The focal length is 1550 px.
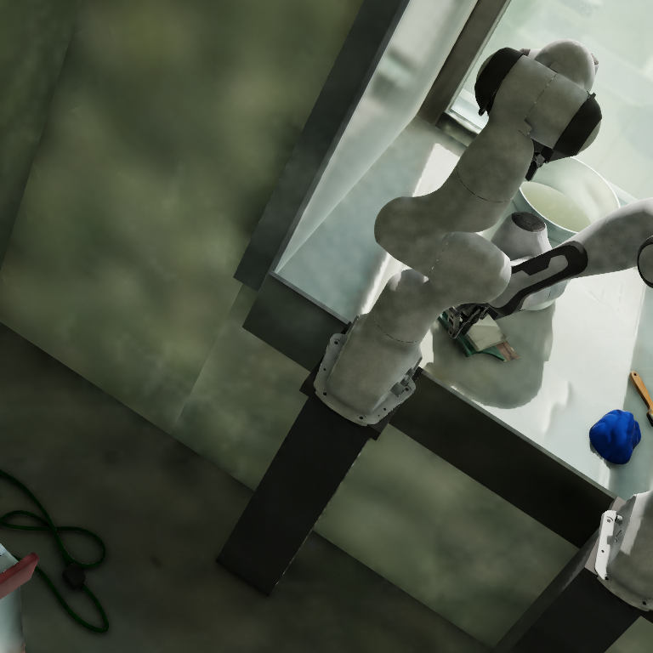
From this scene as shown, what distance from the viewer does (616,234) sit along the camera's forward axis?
9.068 feet

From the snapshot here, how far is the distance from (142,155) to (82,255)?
0.351m

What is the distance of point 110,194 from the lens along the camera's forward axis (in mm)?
3215

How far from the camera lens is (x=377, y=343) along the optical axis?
2.823 metres

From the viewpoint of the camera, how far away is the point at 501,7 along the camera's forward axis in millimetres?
3449

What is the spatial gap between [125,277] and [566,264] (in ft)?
3.325

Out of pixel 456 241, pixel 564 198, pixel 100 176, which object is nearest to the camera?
pixel 456 241

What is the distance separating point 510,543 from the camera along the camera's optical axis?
3.286 meters

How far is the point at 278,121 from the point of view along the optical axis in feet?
9.552

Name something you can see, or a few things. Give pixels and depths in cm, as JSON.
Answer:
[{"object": "green wide scraper", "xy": [505, 349], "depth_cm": 329.1}, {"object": "paint brush", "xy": [647, 400], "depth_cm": 333.5}, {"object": "power cord", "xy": [70, 573], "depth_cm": 322.1}, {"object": "blue cloth", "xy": [616, 445], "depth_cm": 317.9}]

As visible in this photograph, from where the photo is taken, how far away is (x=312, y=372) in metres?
2.869

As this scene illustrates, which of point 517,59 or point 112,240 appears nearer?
point 517,59

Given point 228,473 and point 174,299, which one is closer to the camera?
point 174,299

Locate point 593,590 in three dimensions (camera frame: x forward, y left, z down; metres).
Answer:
(2.929, -0.505, 0.500)

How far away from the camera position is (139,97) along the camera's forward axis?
9.937 feet

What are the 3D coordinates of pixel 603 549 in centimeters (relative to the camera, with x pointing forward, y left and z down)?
(283.8, -50.8, 41.0)

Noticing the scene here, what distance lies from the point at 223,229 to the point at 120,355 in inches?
20.31

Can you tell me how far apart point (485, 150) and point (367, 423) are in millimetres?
606
